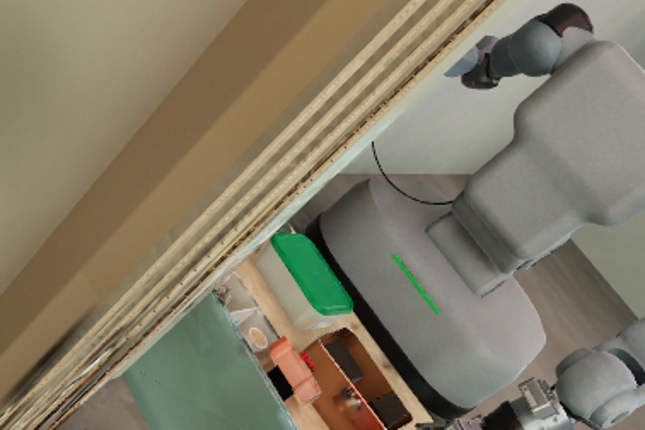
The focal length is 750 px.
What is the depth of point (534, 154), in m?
1.436
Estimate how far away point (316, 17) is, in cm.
56.5
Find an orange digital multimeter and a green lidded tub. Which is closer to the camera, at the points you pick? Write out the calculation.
Orange digital multimeter: at (306, 386), depth ≈ 100.6 cm
Green lidded tub: at (301, 316), depth ≈ 132.2 cm
Compare the depths: 100.6 < 132.2
Answer: orange digital multimeter
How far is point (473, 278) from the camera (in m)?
1.671
